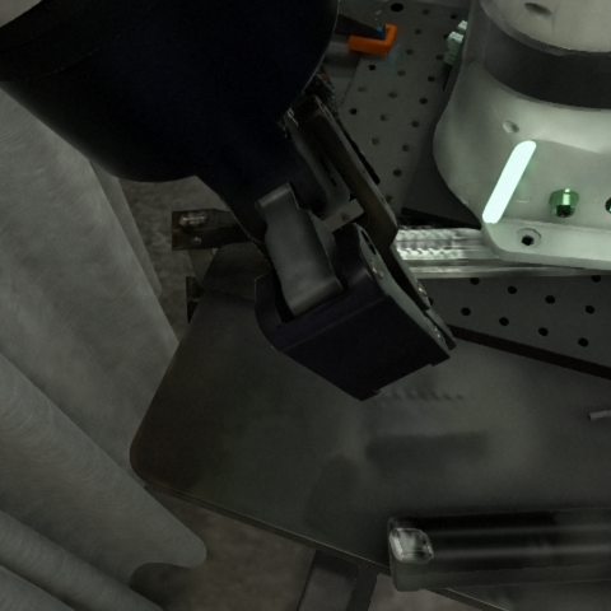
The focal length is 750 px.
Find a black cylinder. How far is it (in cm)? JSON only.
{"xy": [489, 554], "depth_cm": 40.2}
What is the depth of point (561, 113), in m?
0.42
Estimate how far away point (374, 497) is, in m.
0.46
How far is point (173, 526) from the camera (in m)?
1.01
